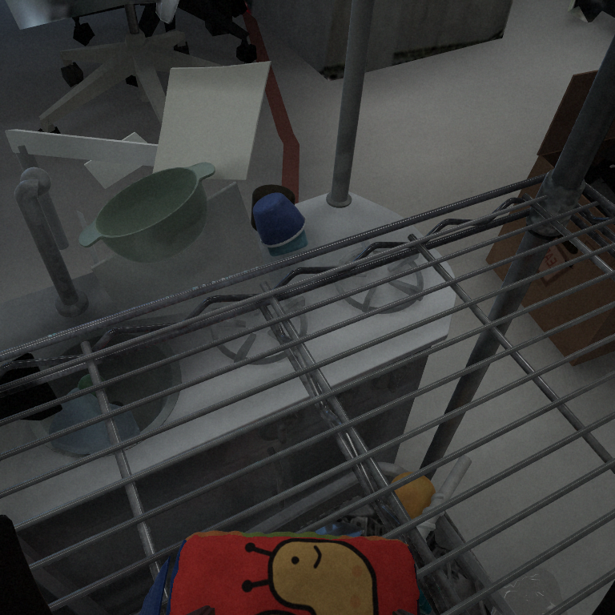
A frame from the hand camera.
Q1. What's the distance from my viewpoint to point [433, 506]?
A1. In camera coordinates, point [433, 506] has a depth of 68.2 cm.

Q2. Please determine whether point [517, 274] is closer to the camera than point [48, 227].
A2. Yep.

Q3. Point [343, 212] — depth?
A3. The scene depth at point [343, 212] is 81.7 cm.

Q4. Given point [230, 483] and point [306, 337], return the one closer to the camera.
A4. From the camera's viewpoint, the closer of point [230, 483] and point [306, 337] is point [306, 337].

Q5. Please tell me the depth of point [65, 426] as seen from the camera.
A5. Measured from the camera, point [65, 426] is 58.9 cm away.

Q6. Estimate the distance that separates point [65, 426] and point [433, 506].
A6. The distance from point [65, 426] to point [433, 506] is 42.9 cm.

